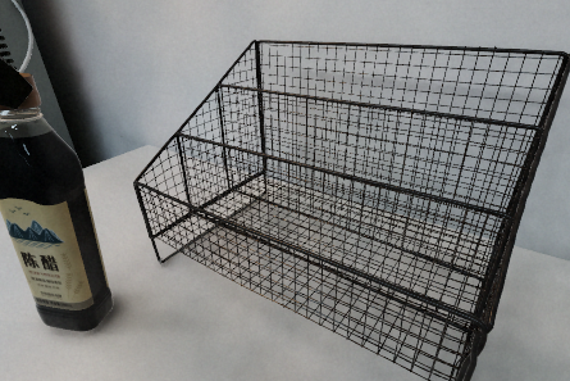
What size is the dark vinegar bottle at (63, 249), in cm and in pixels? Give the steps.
Actual span ≈ 21.4 cm
Edges: (10, 110), (93, 328)
Apparent span = sqrt((93 - 10)^2 + (328 - 110)^2) = 233 px
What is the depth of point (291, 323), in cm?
35.2
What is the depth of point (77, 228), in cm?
30.8
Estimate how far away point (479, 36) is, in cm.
37.2
